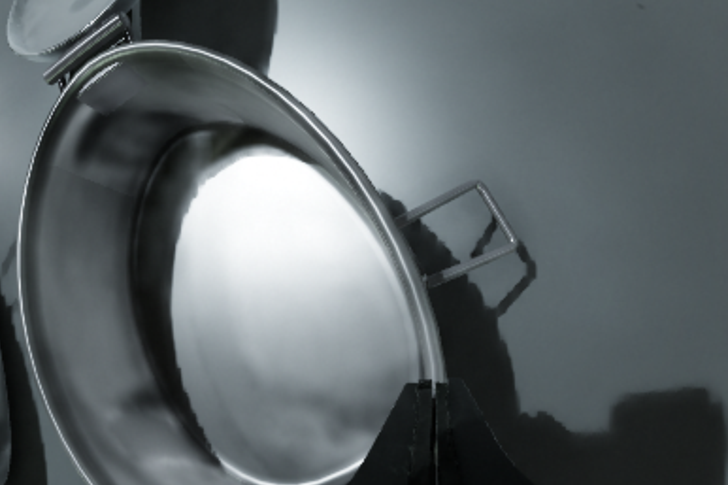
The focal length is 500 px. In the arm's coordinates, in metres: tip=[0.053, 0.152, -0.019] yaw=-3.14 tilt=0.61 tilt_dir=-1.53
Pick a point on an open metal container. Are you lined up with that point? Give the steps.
Open metal container: at (206, 219)
Spot straight below the gripper: (436, 393)
Gap right in the image ≈ -0.087 m
Gap up in the image ≈ 0.053 m
Image right, in the arm's axes = (cos(yaw), sin(yaw)) = (cos(-3.14), sin(-3.14)) = (-1.000, -0.002)
Image up, in the arm's axes = (-sin(yaw), cos(yaw)) = (0.002, -1.000)
Move = gap right × image right + gap up × image up = -0.087 × (-1.000, -0.002) + 0.053 × (0.002, -1.000) = (0.087, -0.053) m
Target = tip + move = (0.053, 0.152) + (0.087, -0.053) = (0.140, 0.099) m
Distance to move = √(0.087² + (-0.053)²) = 0.102 m
Lined up (within 0.02 m)? 0.102 ≥ 0.02, so no
